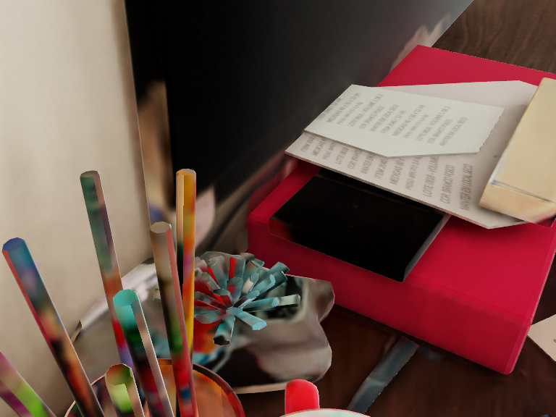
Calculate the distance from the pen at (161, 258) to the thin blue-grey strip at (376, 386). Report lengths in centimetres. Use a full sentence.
Going straight from the pen at (161, 258) to the thin blue-grey strip at (376, 386) covers 18.4 centimeters.
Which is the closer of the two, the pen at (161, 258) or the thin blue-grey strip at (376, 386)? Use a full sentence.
The nearer to the camera, of the pen at (161, 258) and the thin blue-grey strip at (376, 386), is the pen.
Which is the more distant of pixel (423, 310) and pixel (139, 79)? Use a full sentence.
Ranking pixel (423, 310) and pixel (139, 79) by depth, the farther comes out as pixel (423, 310).
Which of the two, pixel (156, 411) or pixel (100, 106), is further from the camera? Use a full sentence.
Of the pair pixel (156, 411) and pixel (100, 106), the one farther out is pixel (100, 106).
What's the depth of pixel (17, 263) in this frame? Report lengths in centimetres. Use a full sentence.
The depth of pixel (17, 263) is 20.6 centimeters.
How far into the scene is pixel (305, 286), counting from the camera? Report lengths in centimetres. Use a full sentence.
The distance between the lens and pixel (305, 286) is 35.3 centimeters.
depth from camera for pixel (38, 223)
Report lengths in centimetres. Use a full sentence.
Measured from the camera, pixel (38, 223) is 28.5 centimeters away.
